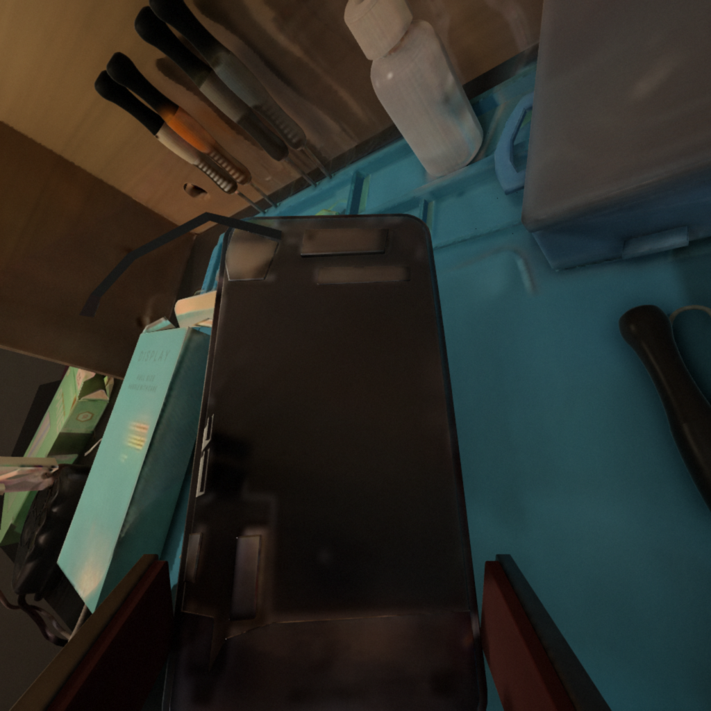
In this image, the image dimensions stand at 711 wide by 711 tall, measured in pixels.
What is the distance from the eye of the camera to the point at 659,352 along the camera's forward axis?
122mm

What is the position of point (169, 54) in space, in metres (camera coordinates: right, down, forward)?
(-0.108, -0.174, 0.224)

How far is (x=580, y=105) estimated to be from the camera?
0.138m

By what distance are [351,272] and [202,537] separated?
0.093m

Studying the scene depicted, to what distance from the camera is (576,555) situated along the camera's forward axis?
13.0 cm

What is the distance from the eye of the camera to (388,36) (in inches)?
6.50

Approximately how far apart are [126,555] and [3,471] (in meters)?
0.196

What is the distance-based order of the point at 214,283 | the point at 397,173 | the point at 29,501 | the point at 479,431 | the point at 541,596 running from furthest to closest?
1. the point at 29,501
2. the point at 214,283
3. the point at 397,173
4. the point at 479,431
5. the point at 541,596

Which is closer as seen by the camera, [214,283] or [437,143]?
[437,143]

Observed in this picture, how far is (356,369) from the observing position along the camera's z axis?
4.81 inches

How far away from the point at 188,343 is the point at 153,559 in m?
0.230

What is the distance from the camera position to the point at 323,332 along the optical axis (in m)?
0.127

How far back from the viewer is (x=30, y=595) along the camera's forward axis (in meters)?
1.140

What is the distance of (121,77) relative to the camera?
23.7 centimetres

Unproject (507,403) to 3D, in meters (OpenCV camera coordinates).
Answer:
(0.063, 0.020, 0.160)

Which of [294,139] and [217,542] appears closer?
[217,542]

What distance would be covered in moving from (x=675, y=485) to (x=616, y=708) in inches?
2.63
